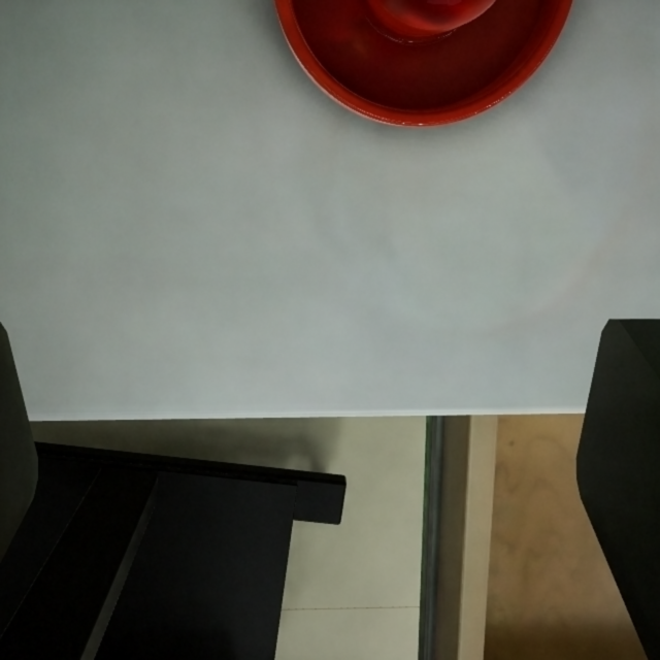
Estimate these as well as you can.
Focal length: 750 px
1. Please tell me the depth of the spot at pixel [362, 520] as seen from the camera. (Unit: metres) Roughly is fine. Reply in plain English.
About 1.19 m from the camera.
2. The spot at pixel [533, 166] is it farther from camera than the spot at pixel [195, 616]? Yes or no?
No.
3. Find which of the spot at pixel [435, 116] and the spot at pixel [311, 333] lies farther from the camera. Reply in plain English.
The farther one is the spot at pixel [311, 333].
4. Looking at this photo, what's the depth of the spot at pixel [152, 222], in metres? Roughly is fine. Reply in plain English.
That's 0.22 m.
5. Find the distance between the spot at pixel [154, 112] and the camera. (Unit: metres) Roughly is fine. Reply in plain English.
Around 0.21 m.
